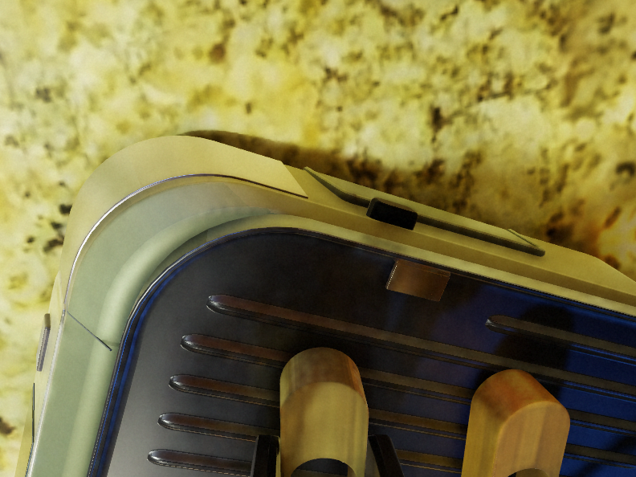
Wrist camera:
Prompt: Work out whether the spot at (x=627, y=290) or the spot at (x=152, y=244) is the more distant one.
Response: spot at (x=627, y=290)

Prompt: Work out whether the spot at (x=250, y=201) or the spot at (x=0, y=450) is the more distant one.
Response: spot at (x=0, y=450)

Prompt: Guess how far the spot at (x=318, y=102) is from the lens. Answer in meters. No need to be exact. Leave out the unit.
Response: 0.23

